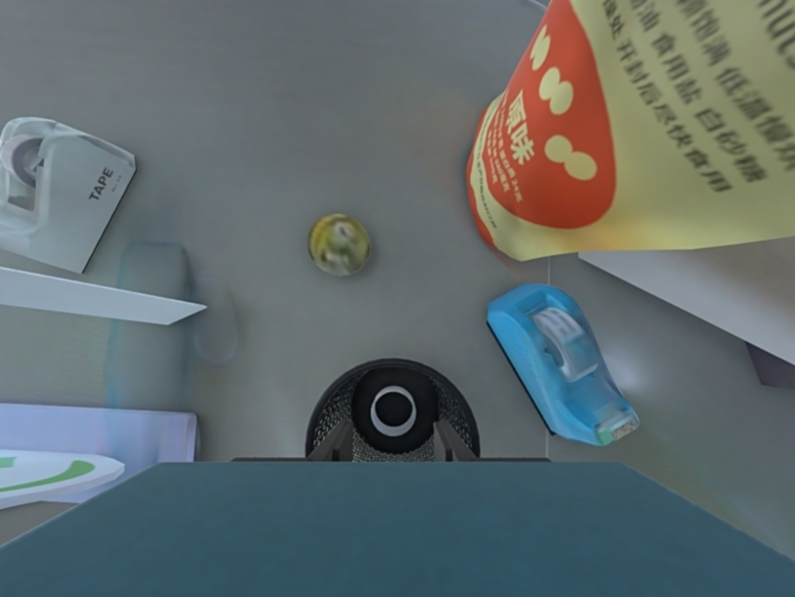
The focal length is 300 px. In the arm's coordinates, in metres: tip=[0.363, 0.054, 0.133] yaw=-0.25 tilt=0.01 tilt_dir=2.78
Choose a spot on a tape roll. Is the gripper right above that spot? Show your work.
Tape roll: pixel (16, 154)
Where the gripper would land: (396, 405)
Error right in the image ≈ -0.270 m
Error up in the image ≈ 0.186 m
Image right, in the arm's axes = (cos(yaw), sin(yaw)) = (cos(-0.25), sin(-0.25)) = (0.969, -0.247)
Image up, in the arm's axes = (-sin(yaw), cos(yaw)) = (0.247, 0.969)
Move = error right × image right + error up × image up = -0.270 × (0.969, -0.247) + 0.186 × (0.247, 0.969) = (-0.216, 0.247) m
Target = tip + move = (0.363, 0.054) + (-0.216, 0.247) = (0.147, 0.301) m
Distance to move = √((-0.216)² + 0.247²) = 0.328 m
Lined up (within 0.02 m)? 0.328 ≥ 0.02, so no
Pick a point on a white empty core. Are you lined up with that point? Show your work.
White empty core: pixel (399, 431)
Where the gripper would land: (396, 405)
Error right in the image ≈ 0.003 m
Error up in the image ≈ -0.017 m
Image right, in the arm's axes = (cos(yaw), sin(yaw)) = (cos(-0.25), sin(-0.25)) = (0.969, -0.247)
Image up, in the arm's axes = (-sin(yaw), cos(yaw)) = (0.247, 0.969)
Move = error right × image right + error up × image up = 0.003 × (0.969, -0.247) + (-0.017) × (0.247, 0.969) = (-0.001, -0.017) m
Target = tip + move = (0.363, 0.054) + (-0.001, -0.017) = (0.362, 0.037) m
Distance to move = √((-0.001)² + (-0.017)²) = 0.017 m
Lined up (within 0.02 m)? 0.017 < 0.02, so yes
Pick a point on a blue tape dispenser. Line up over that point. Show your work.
Blue tape dispenser: pixel (579, 412)
Where the gripper would land: (396, 405)
Error right in the image ≈ 0.127 m
Error up in the image ≈ 0.005 m, ignoring height (the point only appears below the landing spot because of the viewpoint)
Image right, in the arm's axes = (cos(yaw), sin(yaw)) = (cos(-0.25), sin(-0.25)) = (0.969, -0.247)
Image up, in the arm's axes = (-sin(yaw), cos(yaw)) = (0.247, 0.969)
Move = error right × image right + error up × image up = 0.127 × (0.969, -0.247) + 0.005 × (0.247, 0.969) = (0.124, -0.027) m
Target = tip + move = (0.363, 0.054) + (0.124, -0.027) = (0.487, 0.027) m
Distance to move = √(0.124² + (-0.027)²) = 0.127 m
Already lined up (within 0.02 m)? 0.127 ≥ 0.02, so no
